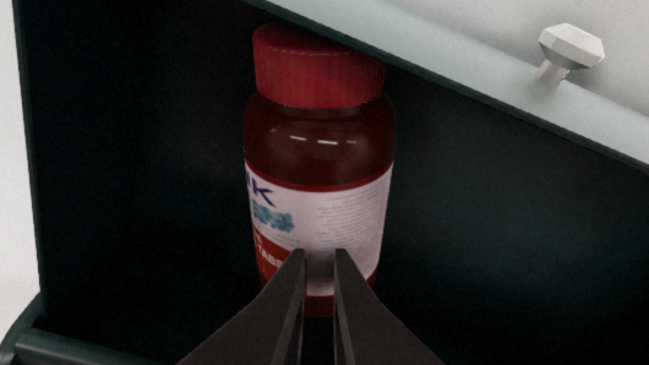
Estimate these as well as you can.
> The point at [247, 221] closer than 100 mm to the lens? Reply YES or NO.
NO
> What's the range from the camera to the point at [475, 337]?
202 mm
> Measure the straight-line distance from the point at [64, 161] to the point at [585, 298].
211 mm
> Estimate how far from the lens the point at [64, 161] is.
100 mm
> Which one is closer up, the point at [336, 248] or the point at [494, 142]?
the point at [336, 248]
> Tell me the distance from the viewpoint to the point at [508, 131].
135 mm
